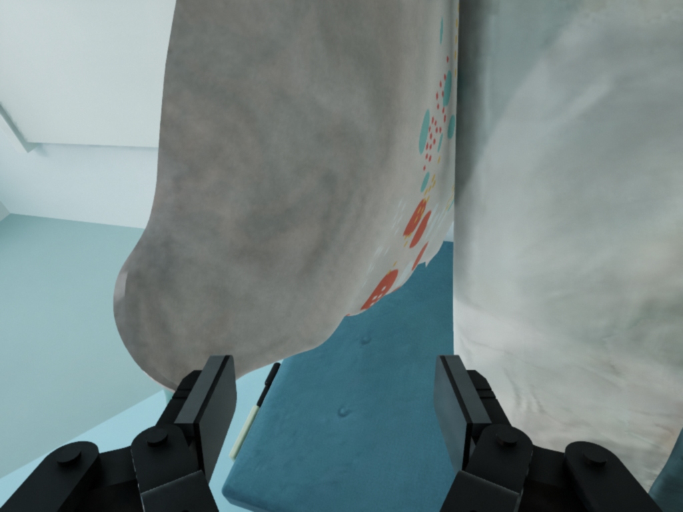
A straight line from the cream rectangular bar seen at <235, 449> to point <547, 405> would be 0.83 m long.
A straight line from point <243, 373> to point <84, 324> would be 1.75 m long.
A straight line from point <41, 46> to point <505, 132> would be 1.75 m long.
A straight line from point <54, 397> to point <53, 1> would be 1.24 m long.
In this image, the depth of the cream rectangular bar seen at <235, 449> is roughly 1.09 m.
